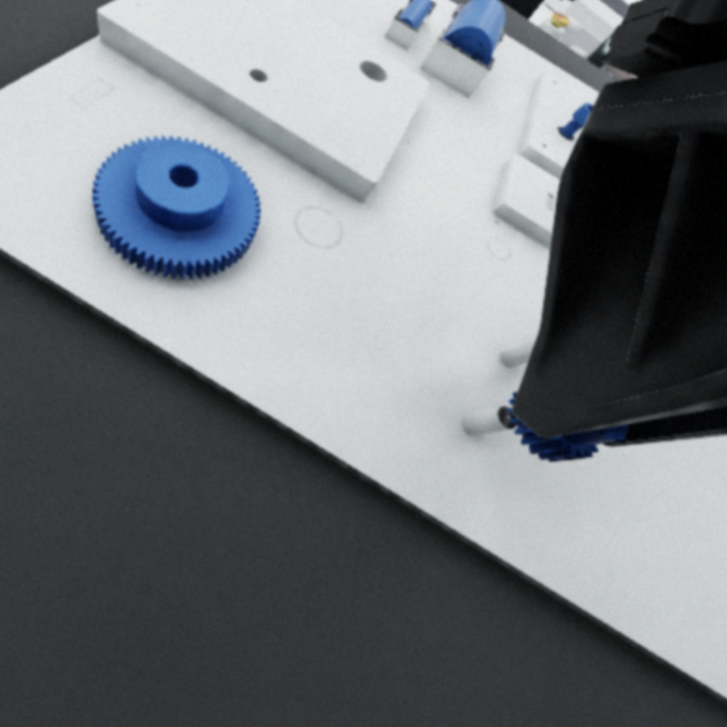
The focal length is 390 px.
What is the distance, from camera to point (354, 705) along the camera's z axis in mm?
129

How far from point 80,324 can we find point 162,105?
110 millimetres

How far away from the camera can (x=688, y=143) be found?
0.261 ft

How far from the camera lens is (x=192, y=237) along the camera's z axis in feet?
0.398

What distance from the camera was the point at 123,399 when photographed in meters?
0.114

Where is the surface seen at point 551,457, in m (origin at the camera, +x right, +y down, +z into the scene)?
(0.049, 0.023, 0.136)

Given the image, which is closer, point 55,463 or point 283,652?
point 55,463

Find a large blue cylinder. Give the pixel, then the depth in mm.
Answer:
(485, 25), 230 mm

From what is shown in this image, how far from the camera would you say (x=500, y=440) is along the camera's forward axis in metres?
0.174

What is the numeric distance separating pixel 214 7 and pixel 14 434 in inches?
8.55

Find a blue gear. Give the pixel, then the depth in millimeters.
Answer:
(186,222), 116 millimeters

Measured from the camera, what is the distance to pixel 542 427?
0.126 m

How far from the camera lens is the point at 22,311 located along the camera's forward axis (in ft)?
0.337

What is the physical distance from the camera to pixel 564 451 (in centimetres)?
13.2

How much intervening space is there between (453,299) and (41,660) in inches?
7.27

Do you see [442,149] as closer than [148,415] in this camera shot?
No

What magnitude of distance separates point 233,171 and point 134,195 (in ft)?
0.137

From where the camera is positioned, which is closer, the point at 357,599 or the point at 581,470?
the point at 357,599

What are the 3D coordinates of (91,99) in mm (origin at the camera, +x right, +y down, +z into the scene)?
(-117, -116, 124)
